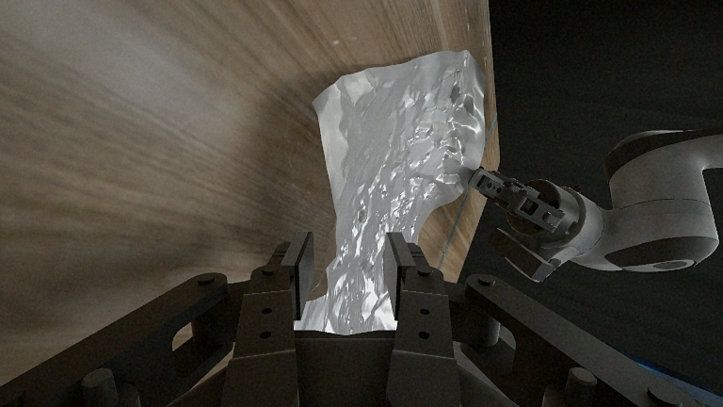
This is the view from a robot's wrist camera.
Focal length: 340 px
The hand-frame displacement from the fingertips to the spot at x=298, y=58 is 2.5 centimeters left, 8.7 centimeters up and 4.6 centimeters forward.
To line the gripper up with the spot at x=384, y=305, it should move 2.8 centimeters right and 10.4 centimeters down.
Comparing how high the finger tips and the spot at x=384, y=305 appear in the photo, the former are higher.
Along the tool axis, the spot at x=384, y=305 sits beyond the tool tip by 12.5 centimeters.
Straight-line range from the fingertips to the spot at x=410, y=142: 17.7 centimeters.
